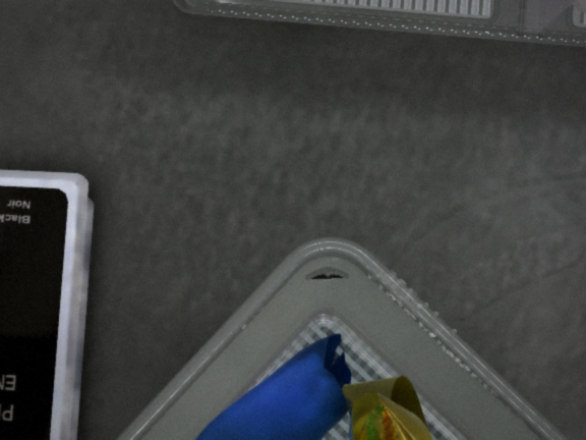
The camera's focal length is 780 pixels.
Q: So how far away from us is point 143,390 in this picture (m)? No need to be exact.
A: 0.22 metres.
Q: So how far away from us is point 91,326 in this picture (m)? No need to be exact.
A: 0.22 metres.
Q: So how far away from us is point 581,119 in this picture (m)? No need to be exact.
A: 0.23 metres.
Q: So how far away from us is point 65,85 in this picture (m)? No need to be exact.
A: 0.23 metres.
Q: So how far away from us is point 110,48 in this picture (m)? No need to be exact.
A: 0.23 metres.
